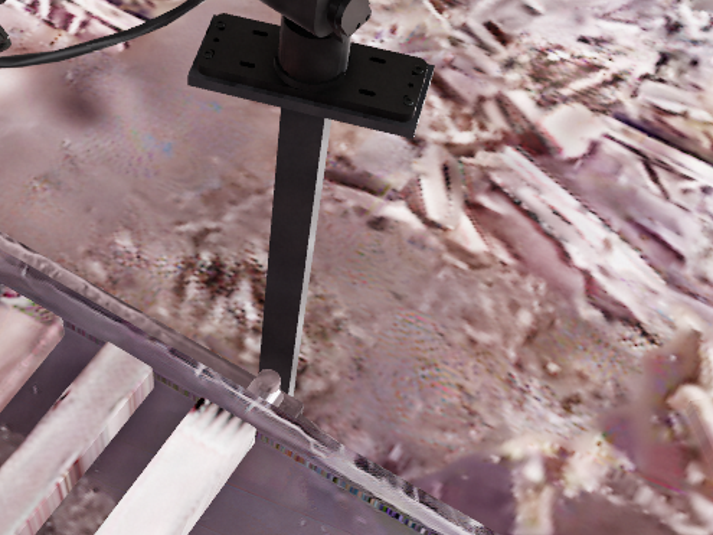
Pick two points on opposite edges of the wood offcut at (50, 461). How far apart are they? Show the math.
Actual size ≈ 5.0 cm
Opposite edges: (23, 439), (76, 483)
Apparent size = √((76 - 23)² + (483 - 439)²) = 69 px
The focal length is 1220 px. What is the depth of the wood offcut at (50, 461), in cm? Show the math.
Distance = focal length × actual size / apparent size = 1220 × 5.0 / 69 = 88.4 cm
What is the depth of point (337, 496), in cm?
91.1
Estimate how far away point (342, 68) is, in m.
1.071
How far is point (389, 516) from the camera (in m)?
0.903
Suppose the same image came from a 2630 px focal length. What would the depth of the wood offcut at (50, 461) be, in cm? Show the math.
Distance = focal length × actual size / apparent size = 2630 × 5.0 / 69 = 190.6 cm
